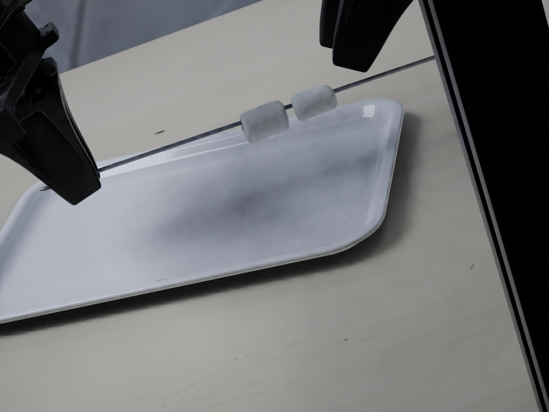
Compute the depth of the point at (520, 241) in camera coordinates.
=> About 52.0 centimetres.
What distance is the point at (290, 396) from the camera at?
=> About 82.7 centimetres.
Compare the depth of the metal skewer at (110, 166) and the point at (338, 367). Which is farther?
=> The metal skewer at (110, 166).
